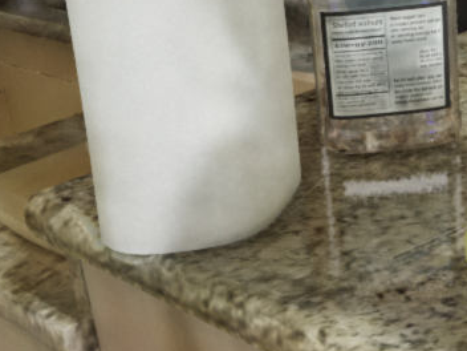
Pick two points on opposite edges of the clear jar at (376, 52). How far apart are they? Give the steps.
Physical span ≈ 11.2 cm
Edge pixels: (313, 58), (457, 46)
Apparent span = sqrt((457 - 313)^2 + (58 - 46)^2) = 144 px
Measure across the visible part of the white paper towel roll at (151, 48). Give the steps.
Physical span ≈ 14.5 cm
Edge pixels: (75, 58), (286, 31)
Apparent span = sqrt((286 - 75)^2 + (58 - 31)^2) = 213 px
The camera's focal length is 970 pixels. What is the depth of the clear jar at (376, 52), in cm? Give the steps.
Distance = focal length * physical span / apparent span = 970 * 11.2 / 144 = 75.4 cm
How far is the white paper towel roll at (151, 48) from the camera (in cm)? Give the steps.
Distance = focal length * physical span / apparent span = 970 * 14.5 / 213 = 66.0 cm
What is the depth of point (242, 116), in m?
0.623
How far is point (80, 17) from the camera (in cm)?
60.5
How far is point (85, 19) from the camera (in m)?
0.603
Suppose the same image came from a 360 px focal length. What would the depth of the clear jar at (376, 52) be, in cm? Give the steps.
Distance = focal length * physical span / apparent span = 360 * 11.2 / 144 = 28.0 cm
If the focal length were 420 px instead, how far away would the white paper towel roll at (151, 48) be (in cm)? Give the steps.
Distance = focal length * physical span / apparent span = 420 * 14.5 / 213 = 28.6 cm
